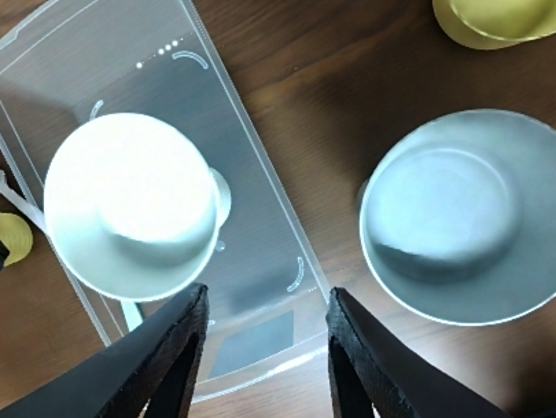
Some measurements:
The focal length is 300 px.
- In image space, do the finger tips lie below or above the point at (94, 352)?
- above
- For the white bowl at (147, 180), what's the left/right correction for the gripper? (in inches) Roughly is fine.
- left: 4 inches
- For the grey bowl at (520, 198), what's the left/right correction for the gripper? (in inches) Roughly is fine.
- right: 6 inches
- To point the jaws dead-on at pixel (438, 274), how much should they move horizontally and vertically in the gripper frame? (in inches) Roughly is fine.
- right: 5 inches, then down: 3 inches
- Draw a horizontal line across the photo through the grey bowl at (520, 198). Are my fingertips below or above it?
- below
